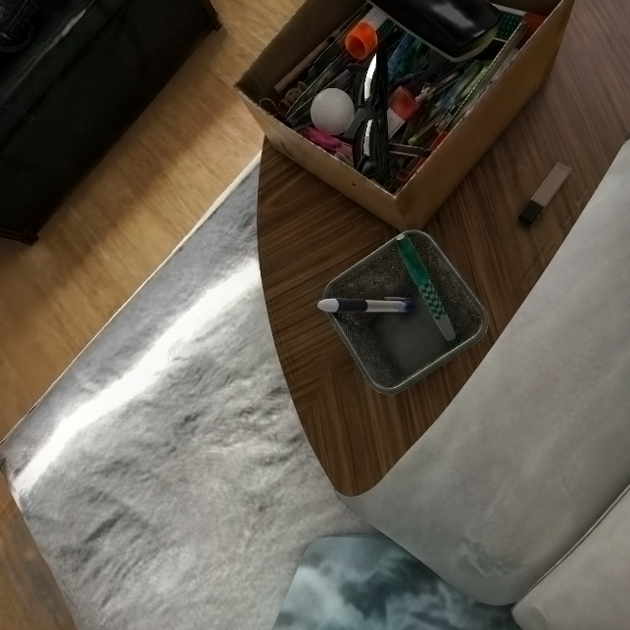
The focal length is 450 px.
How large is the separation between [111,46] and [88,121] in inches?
10.97

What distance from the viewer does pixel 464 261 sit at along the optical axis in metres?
0.441

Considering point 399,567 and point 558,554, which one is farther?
point 399,567

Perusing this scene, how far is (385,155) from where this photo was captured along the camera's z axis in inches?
16.02

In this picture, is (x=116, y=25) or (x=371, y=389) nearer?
(x=371, y=389)

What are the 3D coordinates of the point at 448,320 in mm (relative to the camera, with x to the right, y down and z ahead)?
(118, 5, 398)

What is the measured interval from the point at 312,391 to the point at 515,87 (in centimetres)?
34.0

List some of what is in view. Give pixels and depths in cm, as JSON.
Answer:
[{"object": "mesh pen holder", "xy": [413, 353], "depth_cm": 43.5}, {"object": "sunglasses", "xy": [363, 95], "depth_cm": 42.1}]

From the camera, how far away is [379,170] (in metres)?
0.396

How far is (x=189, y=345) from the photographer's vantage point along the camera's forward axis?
1059 millimetres

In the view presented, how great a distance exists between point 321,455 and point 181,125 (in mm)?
1685

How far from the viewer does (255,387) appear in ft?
3.199

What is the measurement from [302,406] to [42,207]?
178.9 centimetres

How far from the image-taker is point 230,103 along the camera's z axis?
1734 mm

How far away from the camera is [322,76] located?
17.84 inches

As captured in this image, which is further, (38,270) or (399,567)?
(38,270)

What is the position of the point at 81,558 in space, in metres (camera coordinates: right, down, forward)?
(-0.516, 0.540, 1.037)

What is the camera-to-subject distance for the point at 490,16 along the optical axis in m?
0.379
